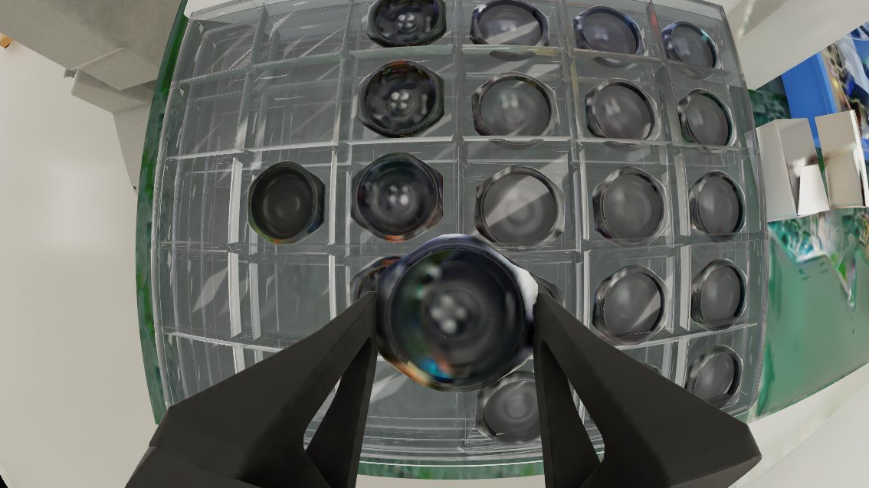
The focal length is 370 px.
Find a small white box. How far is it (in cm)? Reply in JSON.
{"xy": [790, 150], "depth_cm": 29.6}
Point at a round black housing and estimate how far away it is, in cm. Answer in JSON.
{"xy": [391, 93], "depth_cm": 21.6}
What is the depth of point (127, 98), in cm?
53.4
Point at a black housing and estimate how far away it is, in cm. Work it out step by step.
Location: (432, 307)
Opposite edges: (376, 313), (535, 313)
Span in the image = 535 - 376 = 159 px
Real span ≈ 4.8 cm
Depth = focal length * real span / span in the image = 370 * 4.8 / 159 = 11.2 cm
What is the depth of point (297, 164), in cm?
20.3
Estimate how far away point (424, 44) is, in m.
0.215
